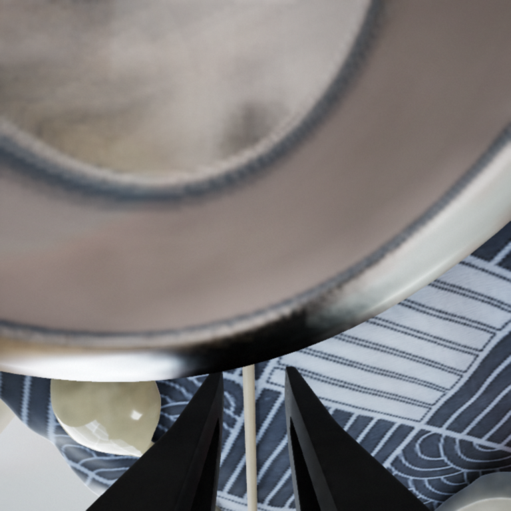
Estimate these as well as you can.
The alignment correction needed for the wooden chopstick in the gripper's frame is 0 centimetres to the left and 5 centimetres down.
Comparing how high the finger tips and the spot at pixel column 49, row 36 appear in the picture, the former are lower.
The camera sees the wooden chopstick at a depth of 13 centimetres.
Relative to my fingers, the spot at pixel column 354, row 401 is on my right.
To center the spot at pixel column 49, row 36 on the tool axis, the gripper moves 5 centimetres to the left and 10 centimetres up.
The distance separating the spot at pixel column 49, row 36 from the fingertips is 11 centimetres.
